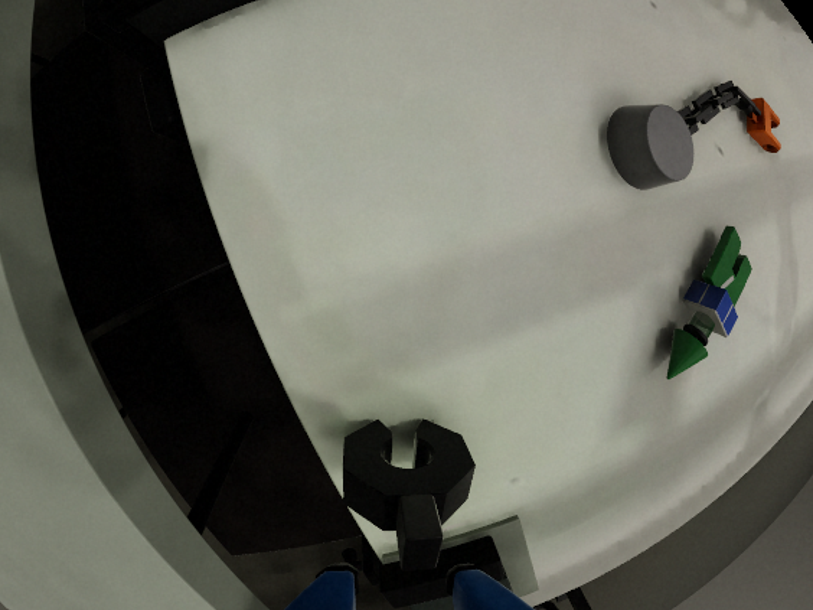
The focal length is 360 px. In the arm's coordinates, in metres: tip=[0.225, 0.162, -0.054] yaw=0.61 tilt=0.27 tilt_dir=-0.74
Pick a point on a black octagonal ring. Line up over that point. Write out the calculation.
Black octagonal ring: at (446, 479)
Where the gripper would land: (383, 518)
Error right in the picture ≈ 0.019 m
Error up in the picture ≈ 0.008 m
Picture right, in the arm's axes = (cos(yaw), sin(yaw)) = (cos(0.61), sin(0.61)) = (0.820, 0.573)
Picture up, in the arm's axes = (-sin(yaw), cos(yaw)) = (-0.573, 0.820)
Move = error right × picture right + error up × picture up = 0.019 × (0.820, 0.573) + 0.008 × (-0.573, 0.820) = (0.011, 0.017) m
Target = tip + move = (0.225, 0.162) + (0.011, 0.017) = (0.236, 0.179) m
Distance to move = √(0.011² + 0.017²) = 0.02025 m
Lined up to begin with (within 0.02 m)? 0.02025 ≥ 0.02, so no
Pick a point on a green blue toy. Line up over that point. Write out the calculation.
Green blue toy: at (722, 297)
Where the gripper would land: (383, 518)
Error right in the picture ≈ 0.149 m
Error up in the picture ≈ 0.063 m
Picture right, in the arm's axes = (cos(yaw), sin(yaw)) = (cos(0.61), sin(0.61)) = (0.820, 0.573)
Picture up, in the arm's axes = (-sin(yaw), cos(yaw)) = (-0.573, 0.820)
Move = error right × picture right + error up × picture up = 0.149 × (0.820, 0.573) + 0.063 × (-0.573, 0.820) = (0.086, 0.137) m
Target = tip + move = (0.225, 0.162) + (0.086, 0.137) = (0.311, 0.299) m
Distance to move = √(0.086² + 0.137²) = 0.162 m
Lined up to begin with (within 0.02 m)? 0.162 ≥ 0.02, so no
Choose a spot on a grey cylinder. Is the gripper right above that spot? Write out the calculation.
Grey cylinder: at (663, 142)
Where the gripper would land: (383, 518)
Error right in the picture ≈ 0.101 m
Error up in the picture ≈ 0.118 m
Picture right, in the arm's axes = (cos(yaw), sin(yaw)) = (cos(0.61), sin(0.61)) = (0.820, 0.573)
Picture up, in the arm's axes = (-sin(yaw), cos(yaw)) = (-0.573, 0.820)
Move = error right × picture right + error up × picture up = 0.101 × (0.820, 0.573) + 0.118 × (-0.573, 0.820) = (0.015, 0.155) m
Target = tip + move = (0.225, 0.162) + (0.015, 0.155) = (0.240, 0.317) m
Distance to move = √(0.015² + 0.155²) = 0.156 m
Lined up (within 0.02 m)? 0.156 ≥ 0.02, so no
